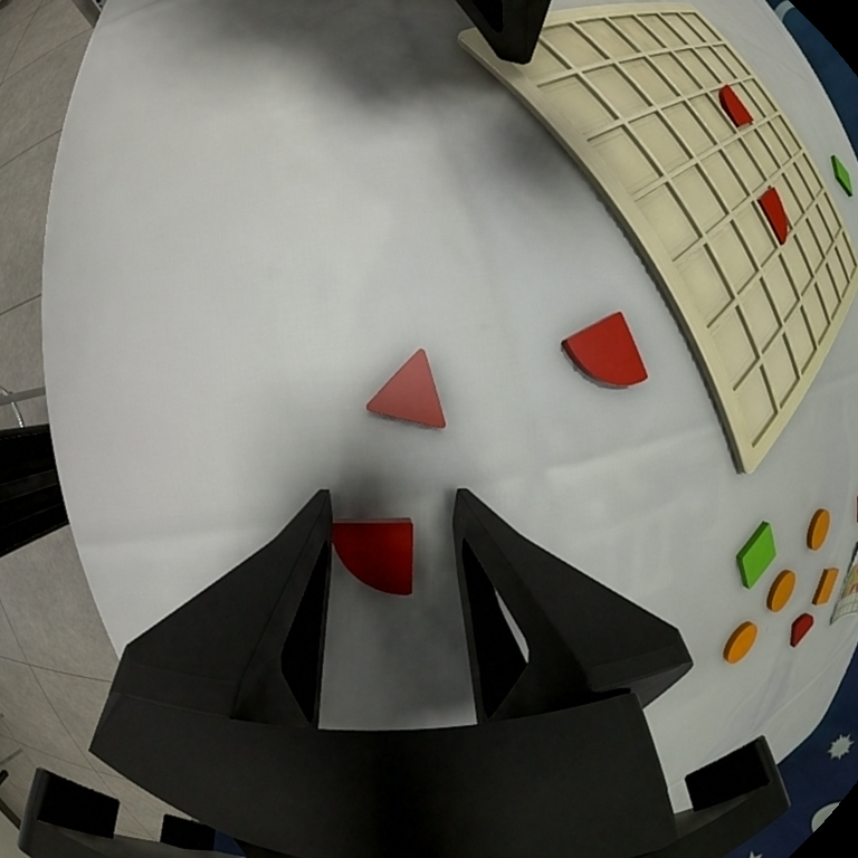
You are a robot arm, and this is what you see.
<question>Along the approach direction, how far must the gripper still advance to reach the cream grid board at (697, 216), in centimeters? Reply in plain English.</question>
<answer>The along-axis distance from the fingertips to the cream grid board at (697, 216) works out to 5.7cm.</answer>
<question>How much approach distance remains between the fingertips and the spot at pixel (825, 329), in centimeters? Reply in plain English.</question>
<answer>Measured along the approach axis, the fingertips are short of the spot at pixel (825, 329) by 4.3cm.</answer>
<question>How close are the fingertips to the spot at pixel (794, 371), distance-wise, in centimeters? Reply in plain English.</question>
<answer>The spot at pixel (794, 371) lies roughly 20.6cm from the fingertips.</answer>
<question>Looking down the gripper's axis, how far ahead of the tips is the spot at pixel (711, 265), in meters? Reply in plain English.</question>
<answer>Along where the gripper points, the separation between its tips and the spot at pixel (711, 265) is 0.047m.</answer>
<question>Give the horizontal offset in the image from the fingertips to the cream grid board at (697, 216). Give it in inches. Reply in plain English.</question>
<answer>The arm's lateral step to align the jaws with the cream grid board at (697, 216) is 5.1in to the right.</answer>
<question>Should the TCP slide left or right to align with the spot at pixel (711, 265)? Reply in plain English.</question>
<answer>Relative to my fingers, the spot at pixel (711, 265) is on my right.</answer>
